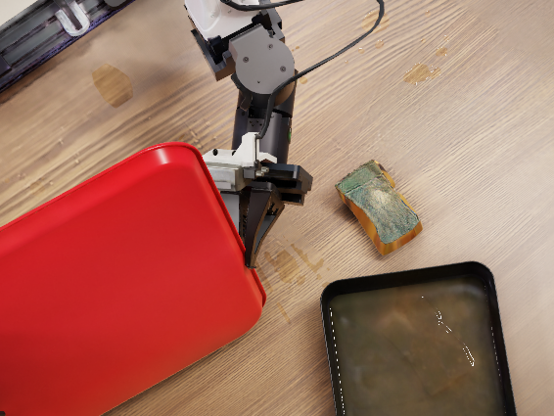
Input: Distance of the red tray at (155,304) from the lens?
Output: 1.48 m
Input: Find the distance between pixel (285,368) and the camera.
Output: 1.64 m
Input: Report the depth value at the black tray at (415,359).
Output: 1.62 m
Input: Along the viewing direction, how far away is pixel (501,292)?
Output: 1.64 m
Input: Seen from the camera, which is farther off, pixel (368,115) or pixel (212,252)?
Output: Pixel (368,115)
